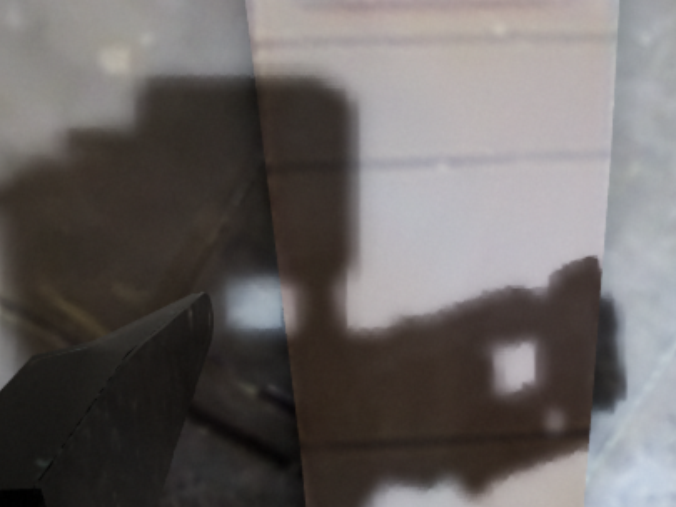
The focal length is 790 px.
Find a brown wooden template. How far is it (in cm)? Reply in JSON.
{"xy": [449, 202], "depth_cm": 18.0}
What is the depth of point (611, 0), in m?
0.18
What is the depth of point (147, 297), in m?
0.18
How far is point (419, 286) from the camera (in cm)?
18.2
